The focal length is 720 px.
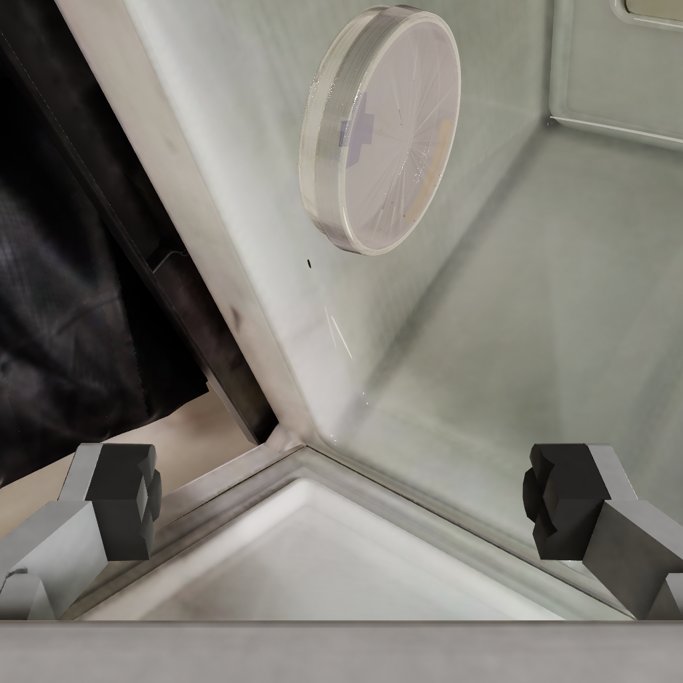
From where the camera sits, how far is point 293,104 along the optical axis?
9.92 inches

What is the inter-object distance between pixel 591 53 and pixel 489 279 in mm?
145

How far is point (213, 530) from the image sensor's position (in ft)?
1.030

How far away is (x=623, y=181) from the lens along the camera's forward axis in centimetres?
44.7

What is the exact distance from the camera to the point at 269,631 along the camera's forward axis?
9.8cm

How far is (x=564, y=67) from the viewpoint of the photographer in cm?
44.9

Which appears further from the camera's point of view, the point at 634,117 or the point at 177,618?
the point at 634,117

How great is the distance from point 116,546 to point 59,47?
0.542 ft

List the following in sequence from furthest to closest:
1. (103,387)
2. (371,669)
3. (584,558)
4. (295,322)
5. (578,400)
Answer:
(578,400)
(103,387)
(295,322)
(584,558)
(371,669)

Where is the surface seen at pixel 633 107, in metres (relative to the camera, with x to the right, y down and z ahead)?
(0.175, -0.140, 0.445)

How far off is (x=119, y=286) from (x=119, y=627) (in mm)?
237

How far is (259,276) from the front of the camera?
0.898 feet

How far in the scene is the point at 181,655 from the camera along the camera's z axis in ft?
0.308

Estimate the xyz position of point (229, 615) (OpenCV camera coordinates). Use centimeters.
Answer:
(-4.3, 10.6, 27.1)

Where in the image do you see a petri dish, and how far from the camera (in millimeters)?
[390,126], 275 millimeters

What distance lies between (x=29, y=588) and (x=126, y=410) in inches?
9.73

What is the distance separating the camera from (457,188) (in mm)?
405

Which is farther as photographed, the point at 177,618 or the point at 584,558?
the point at 177,618
